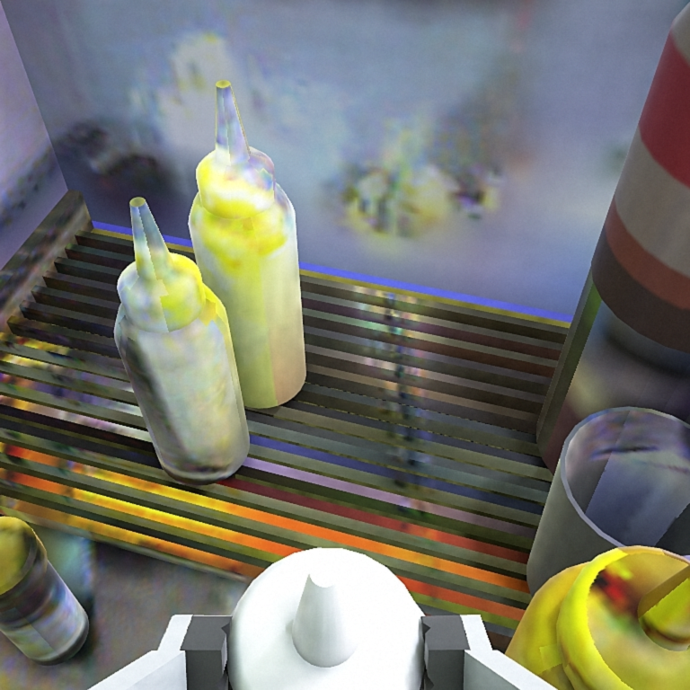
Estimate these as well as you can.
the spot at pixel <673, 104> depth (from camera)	245mm
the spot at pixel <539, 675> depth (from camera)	208mm
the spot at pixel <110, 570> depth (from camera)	391mm
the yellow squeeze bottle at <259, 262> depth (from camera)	350mm
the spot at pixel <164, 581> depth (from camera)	387mm
